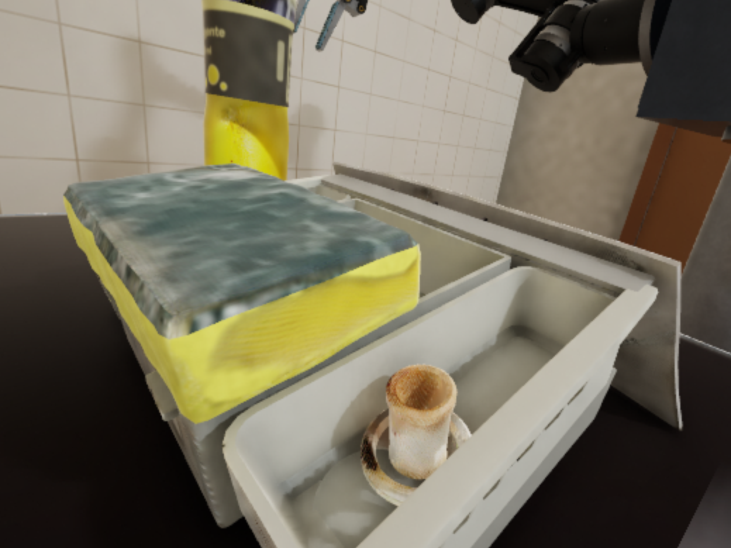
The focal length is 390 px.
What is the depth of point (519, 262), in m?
0.158
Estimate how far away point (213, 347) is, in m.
0.074
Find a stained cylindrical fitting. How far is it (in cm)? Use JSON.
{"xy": [427, 424], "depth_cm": 9.3}
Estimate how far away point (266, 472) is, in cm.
9.1
